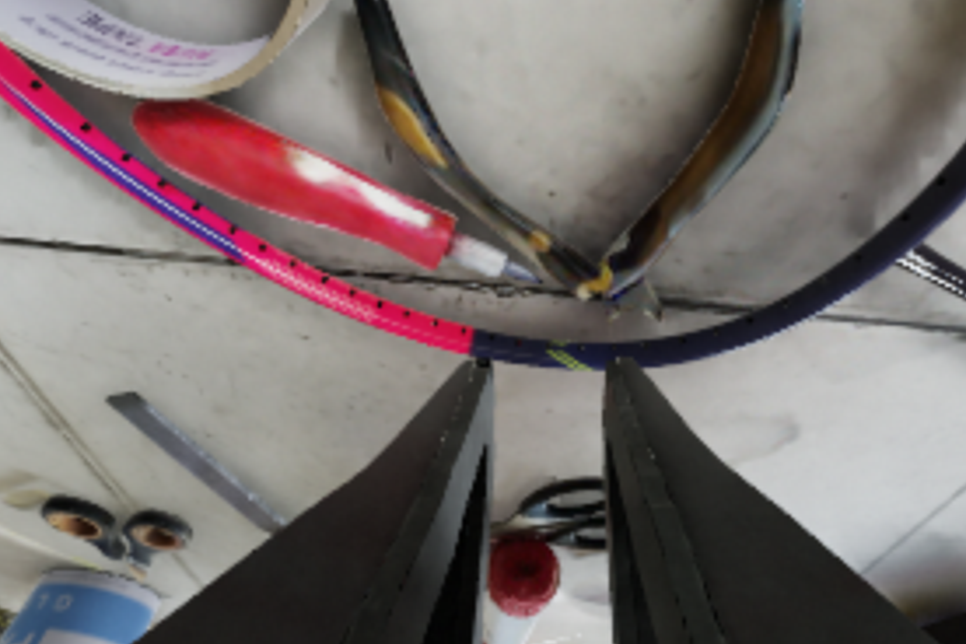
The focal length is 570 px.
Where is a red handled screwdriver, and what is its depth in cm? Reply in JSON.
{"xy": [180, 127], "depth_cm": 13.1}
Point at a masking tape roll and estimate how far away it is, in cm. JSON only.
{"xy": [64, 33], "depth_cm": 11.8}
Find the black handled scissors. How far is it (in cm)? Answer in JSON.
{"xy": [561, 530], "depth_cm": 28.8}
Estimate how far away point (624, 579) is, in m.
0.08
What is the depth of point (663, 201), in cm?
14.7
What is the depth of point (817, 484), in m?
0.26
